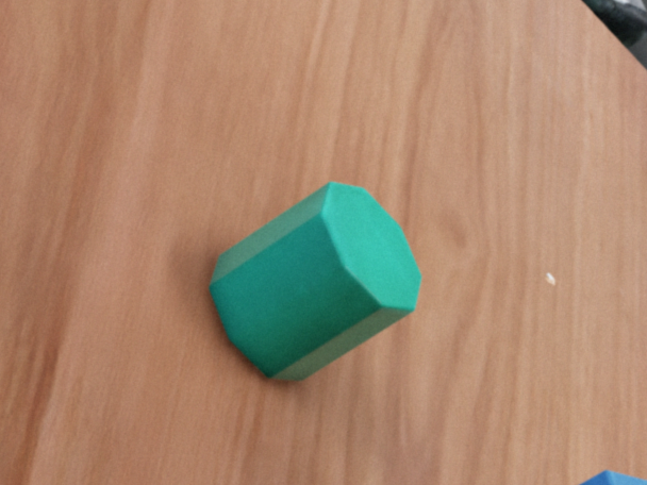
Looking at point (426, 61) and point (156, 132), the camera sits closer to point (156, 132).
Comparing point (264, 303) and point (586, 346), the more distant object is point (586, 346).
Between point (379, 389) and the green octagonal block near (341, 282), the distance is 7.3 cm.
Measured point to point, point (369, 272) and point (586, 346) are 19.6 cm apart.
